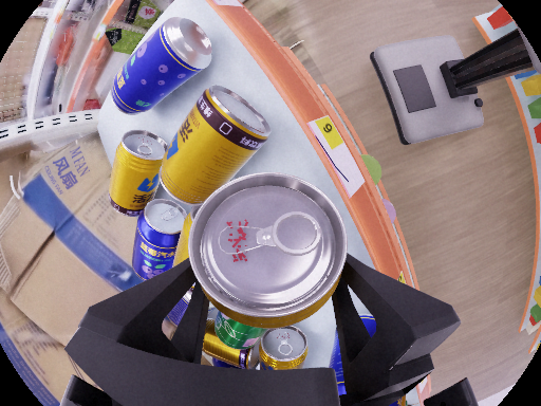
pre-approach gripper alignment for the blue can near column 162, row 50 ... Left by 9.1 centimetres / up by 13.3 centimetres
the gold can near column 191, row 163 horizontal offset from tool tip ... Left by 5.9 centimetres
the blue can near column 162, row 50 depth along approach from the jaw tips ... 8.3 centimetres
TCP vertical move in camera frame for the gold can near column 191, row 163 ... Up
